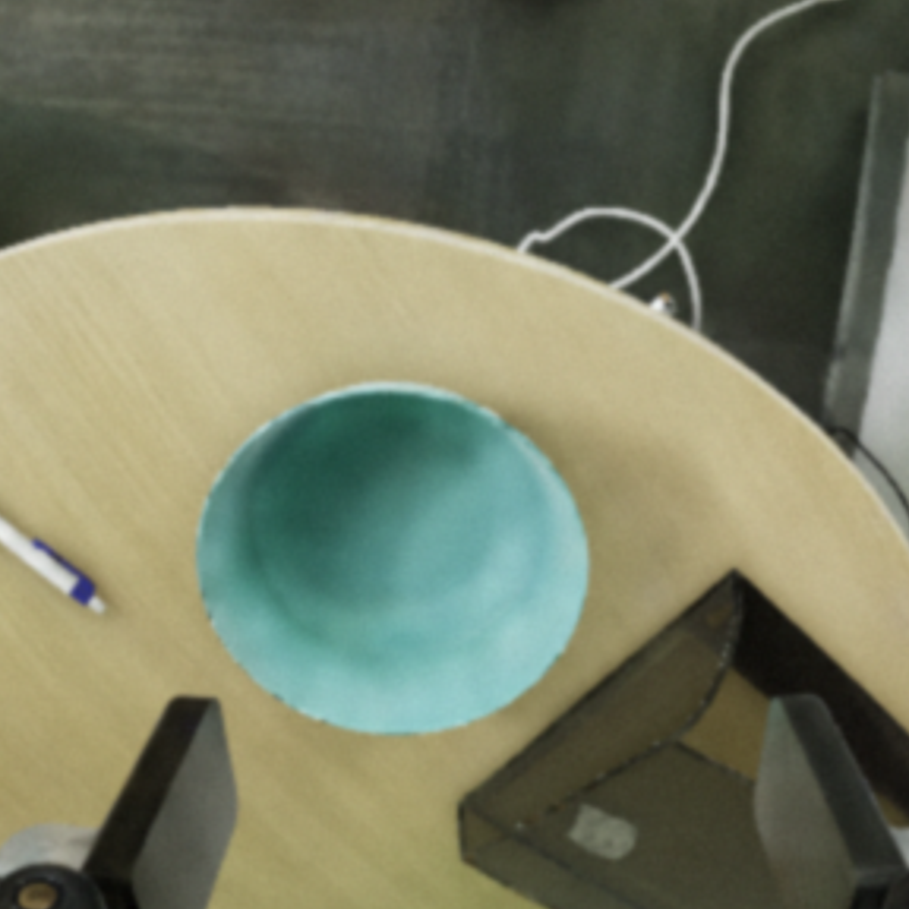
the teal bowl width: 17.1 centimetres
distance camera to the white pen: 42.7 centimetres
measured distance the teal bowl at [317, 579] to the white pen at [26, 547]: 15.8 centimetres
